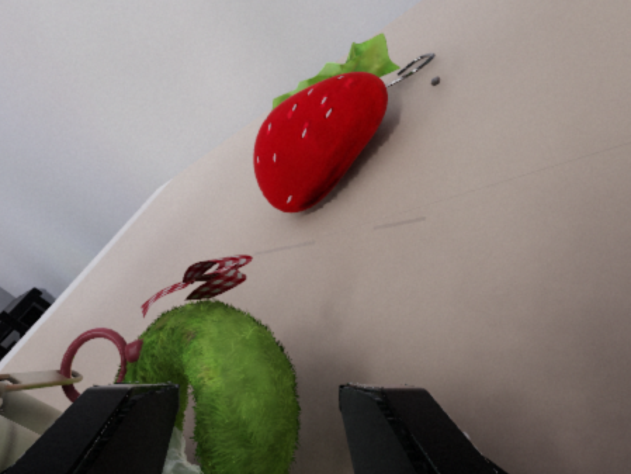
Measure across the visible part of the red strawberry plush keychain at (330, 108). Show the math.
Actual size ≈ 13.0 cm
Edge pixels: (264, 195), (385, 36)
Size in the image = sqrt((385 - 264)^2 + (195 - 36)^2) = 200 px
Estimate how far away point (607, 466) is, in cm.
6.4
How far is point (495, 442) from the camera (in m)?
0.077
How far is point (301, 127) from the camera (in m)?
0.209
